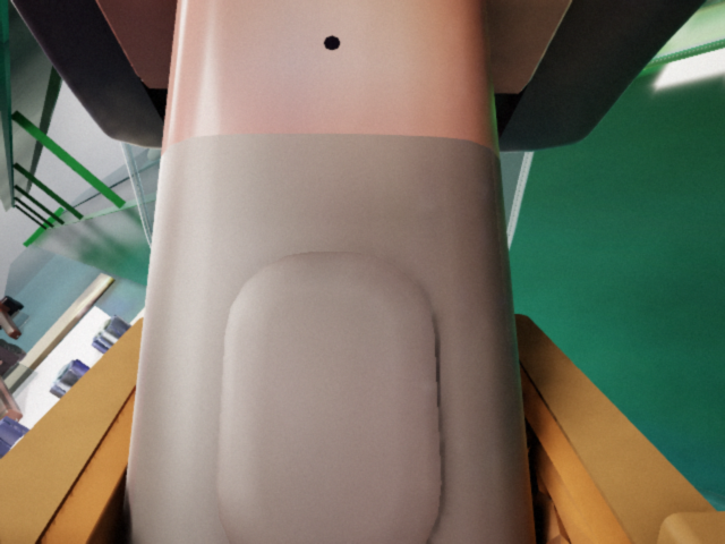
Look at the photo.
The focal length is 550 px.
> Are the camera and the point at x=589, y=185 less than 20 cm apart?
No.
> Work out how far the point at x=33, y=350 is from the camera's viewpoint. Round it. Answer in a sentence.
It's roughly 139 cm from the lens.
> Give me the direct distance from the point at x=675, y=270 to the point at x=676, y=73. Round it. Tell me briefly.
Looks like 20 cm.
